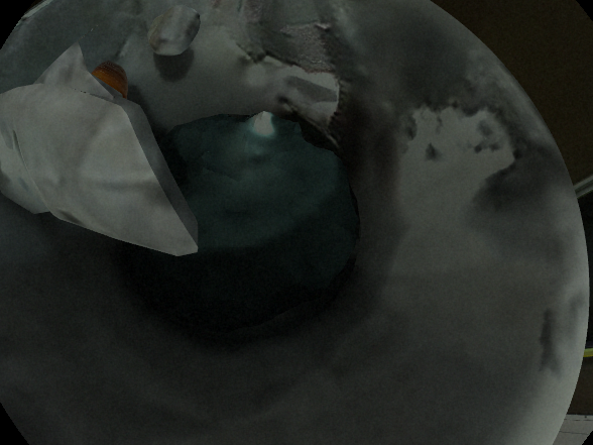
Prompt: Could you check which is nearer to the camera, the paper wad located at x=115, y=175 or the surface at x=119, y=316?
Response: The paper wad located at x=115, y=175

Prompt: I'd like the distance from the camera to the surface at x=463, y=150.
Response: 10.2 cm

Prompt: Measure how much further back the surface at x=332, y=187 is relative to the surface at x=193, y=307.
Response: 3.3 cm

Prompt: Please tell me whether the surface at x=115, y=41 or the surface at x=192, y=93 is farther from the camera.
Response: The surface at x=192, y=93

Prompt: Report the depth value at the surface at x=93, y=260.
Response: 10.5 cm

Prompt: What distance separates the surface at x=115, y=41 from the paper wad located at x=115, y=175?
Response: 13.7 cm

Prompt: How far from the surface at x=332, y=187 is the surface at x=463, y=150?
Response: 8.8 cm

